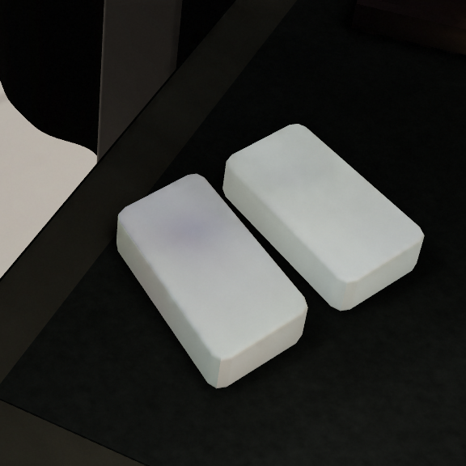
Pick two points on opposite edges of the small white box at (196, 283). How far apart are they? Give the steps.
True size ~ 3.3 cm
Edges: (158, 310), (258, 242)
Size in the image = sqrt((258 - 158)**2 + (310 - 242)**2) = 121 px
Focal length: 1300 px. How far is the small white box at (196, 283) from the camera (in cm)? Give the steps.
Depth = focal length * true size / size in the image = 1300 * 3.3 / 121 = 35.5 cm
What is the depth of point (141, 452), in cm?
31.1
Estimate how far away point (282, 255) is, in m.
0.360
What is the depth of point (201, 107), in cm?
41.2
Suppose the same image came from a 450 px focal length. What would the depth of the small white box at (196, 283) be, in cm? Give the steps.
Depth = focal length * true size / size in the image = 450 * 3.3 / 121 = 12.3 cm
